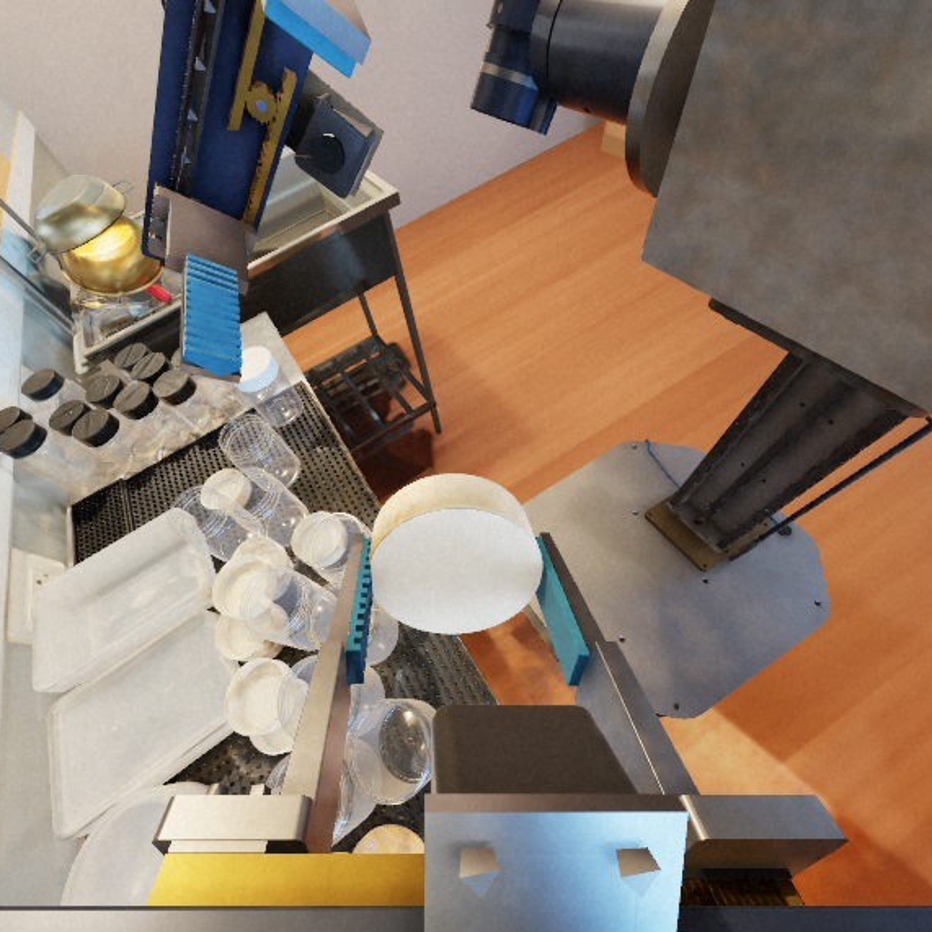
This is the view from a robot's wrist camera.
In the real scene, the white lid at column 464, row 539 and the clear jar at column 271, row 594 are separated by 32.3 centimetres, point to point.
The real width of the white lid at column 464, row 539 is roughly 5.7 centimetres.
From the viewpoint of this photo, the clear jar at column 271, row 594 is 39.2 centimetres away.
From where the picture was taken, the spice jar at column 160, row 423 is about 57.3 centimetres away.
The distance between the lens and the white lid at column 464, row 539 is 12.9 centimetres.
